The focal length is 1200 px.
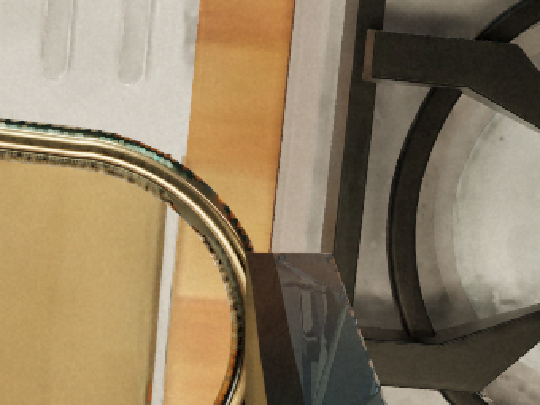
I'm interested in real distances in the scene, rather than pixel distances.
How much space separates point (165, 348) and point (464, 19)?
4.29 inches

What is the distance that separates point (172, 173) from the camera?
0.319 feet

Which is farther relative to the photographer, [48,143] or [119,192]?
[119,192]

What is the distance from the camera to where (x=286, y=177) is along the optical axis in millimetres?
284

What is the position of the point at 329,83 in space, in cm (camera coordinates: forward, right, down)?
(27.4, 1.3, -2.7)

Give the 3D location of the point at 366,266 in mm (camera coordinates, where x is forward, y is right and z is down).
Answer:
(280, 22, 15)

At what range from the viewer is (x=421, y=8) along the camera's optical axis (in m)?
0.275

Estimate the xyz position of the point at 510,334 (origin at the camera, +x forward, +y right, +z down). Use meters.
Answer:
(0.265, 0.052, 0.028)

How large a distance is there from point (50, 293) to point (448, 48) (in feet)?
0.568

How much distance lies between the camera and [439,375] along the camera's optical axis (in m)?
0.264

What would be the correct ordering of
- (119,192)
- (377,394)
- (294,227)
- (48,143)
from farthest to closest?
(119,192), (294,227), (48,143), (377,394)

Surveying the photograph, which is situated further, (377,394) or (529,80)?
(529,80)

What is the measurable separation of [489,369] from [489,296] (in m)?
0.022

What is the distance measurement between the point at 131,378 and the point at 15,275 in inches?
1.93

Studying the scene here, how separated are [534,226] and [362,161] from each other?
0.142ft

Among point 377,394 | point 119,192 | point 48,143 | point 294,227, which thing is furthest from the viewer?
point 119,192

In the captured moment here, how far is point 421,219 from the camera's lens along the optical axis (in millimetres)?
279

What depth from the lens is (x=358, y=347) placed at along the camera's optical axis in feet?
0.267

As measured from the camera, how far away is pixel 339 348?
3.19 inches

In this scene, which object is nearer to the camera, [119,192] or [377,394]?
[377,394]

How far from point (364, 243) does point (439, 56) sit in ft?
0.159

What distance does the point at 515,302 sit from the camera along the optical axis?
279mm

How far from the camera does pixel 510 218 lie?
27.6 centimetres
